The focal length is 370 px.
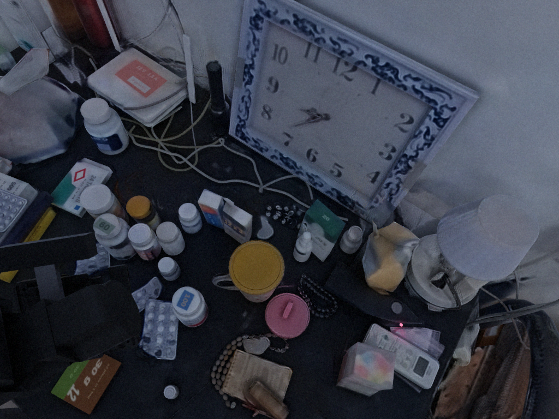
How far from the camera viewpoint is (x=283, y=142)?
750mm

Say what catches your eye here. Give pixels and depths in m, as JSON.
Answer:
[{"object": "flat black case", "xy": [355, 281], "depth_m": 0.657}, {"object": "white table lamp", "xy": [476, 257], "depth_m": 0.511}, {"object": "wall clock", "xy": [289, 113], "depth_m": 0.697}, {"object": "tall box", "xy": [362, 358], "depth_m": 0.521}, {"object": "large blister pack", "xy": [165, 334], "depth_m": 0.619}, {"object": "brown elongated block", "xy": [277, 403], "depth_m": 0.566}]

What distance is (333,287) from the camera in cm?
65.0

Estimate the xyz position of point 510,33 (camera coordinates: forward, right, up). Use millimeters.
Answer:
(426, 264, 202)

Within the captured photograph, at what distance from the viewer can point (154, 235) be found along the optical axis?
2.100 feet

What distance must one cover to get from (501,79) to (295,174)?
1.312 feet

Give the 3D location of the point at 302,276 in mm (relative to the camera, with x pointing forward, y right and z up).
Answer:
(674, 42, -121)

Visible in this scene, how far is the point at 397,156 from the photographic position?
2.042 feet

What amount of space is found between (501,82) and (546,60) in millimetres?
54

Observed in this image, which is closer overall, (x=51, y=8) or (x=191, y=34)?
(x=191, y=34)

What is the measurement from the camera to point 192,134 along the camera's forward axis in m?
0.803

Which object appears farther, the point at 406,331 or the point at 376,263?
the point at 406,331

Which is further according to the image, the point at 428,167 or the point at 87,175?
the point at 87,175

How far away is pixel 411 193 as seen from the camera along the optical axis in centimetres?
74.1

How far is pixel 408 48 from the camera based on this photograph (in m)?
0.514

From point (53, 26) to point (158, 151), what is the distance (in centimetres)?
44.0

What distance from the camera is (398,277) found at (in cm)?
63.1

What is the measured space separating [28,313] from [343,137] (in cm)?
52.4
